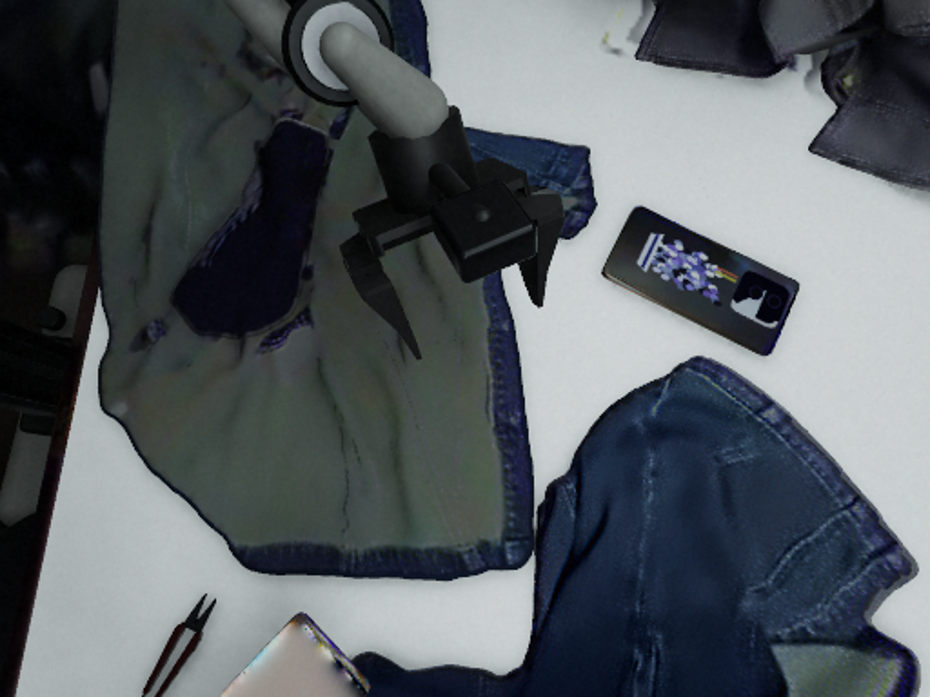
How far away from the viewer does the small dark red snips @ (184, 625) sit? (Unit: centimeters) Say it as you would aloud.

Fifty centimetres.

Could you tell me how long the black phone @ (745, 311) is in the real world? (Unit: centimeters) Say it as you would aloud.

Sixteen centimetres.

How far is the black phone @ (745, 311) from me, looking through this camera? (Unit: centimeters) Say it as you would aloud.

Fifty-seven centimetres.

